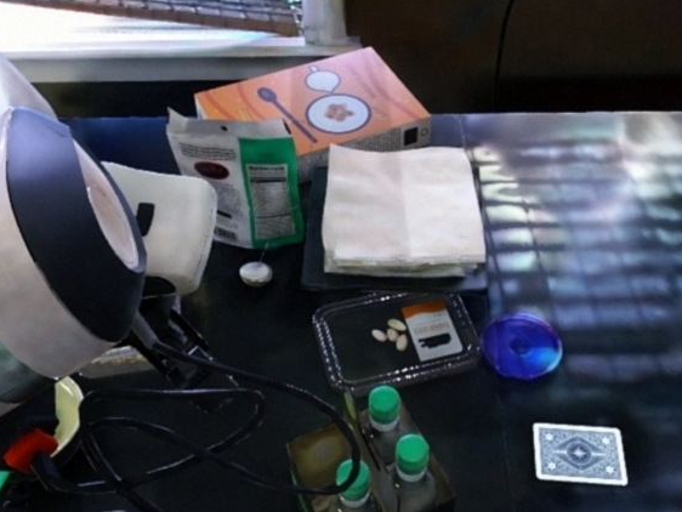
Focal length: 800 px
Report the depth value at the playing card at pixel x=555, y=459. 80.0cm
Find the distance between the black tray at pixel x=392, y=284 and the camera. 91.7cm
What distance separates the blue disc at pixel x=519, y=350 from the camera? 88.9cm
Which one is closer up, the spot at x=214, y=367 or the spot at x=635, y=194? The spot at x=214, y=367
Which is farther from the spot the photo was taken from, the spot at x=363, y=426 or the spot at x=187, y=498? The spot at x=187, y=498
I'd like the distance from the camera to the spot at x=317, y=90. 116.1cm
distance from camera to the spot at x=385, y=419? 66.3cm
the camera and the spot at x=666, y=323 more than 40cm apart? Yep
